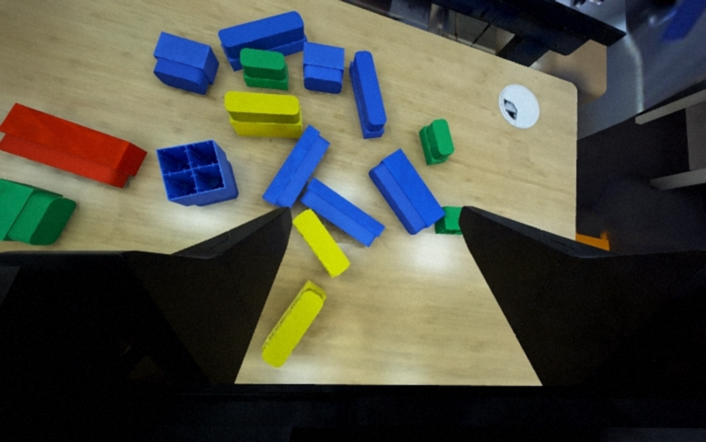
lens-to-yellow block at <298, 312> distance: 0.26 m
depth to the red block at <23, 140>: 0.26 m
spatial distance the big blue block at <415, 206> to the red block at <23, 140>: 0.50 m
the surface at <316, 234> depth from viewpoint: 0.28 m
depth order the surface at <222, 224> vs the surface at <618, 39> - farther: the surface at <618, 39>
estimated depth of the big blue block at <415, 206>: 0.33 m
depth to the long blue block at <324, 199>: 0.31 m
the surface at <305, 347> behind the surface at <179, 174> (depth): 0.05 m
